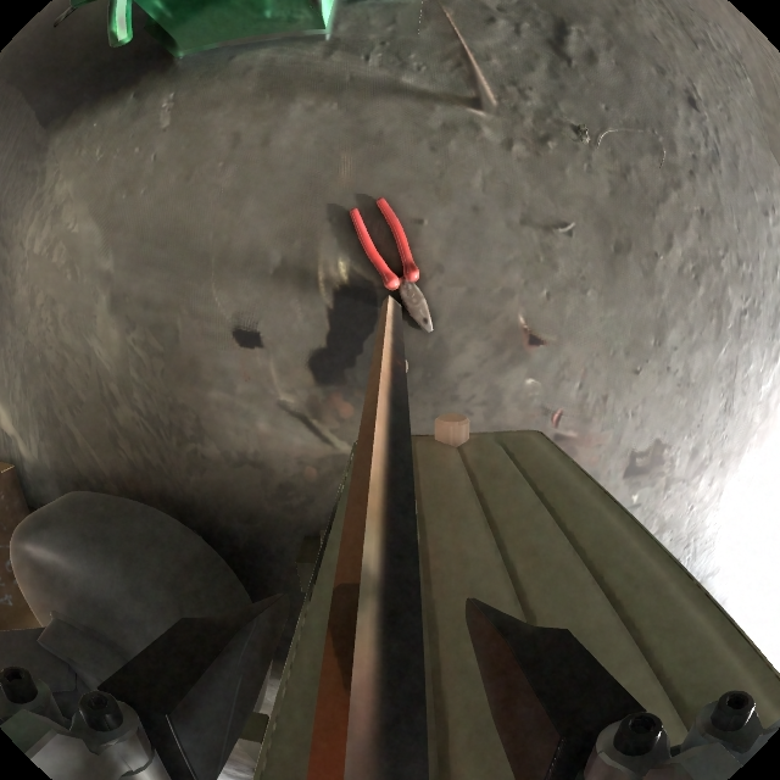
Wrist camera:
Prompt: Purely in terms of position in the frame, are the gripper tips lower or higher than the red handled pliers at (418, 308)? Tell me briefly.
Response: The gripper tips are lower in the frame.

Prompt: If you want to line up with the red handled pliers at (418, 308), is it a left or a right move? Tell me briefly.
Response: Right, no doubt.

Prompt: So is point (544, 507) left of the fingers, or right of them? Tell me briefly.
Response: That's right.

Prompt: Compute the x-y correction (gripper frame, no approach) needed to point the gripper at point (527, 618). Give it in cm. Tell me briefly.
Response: Shift it 6.3 cm right and 3.6 cm down.

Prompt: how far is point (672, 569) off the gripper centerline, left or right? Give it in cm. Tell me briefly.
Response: Best guess: 15.3 cm right.

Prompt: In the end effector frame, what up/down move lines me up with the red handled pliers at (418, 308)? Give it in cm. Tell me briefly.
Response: Go 21.6 cm up.

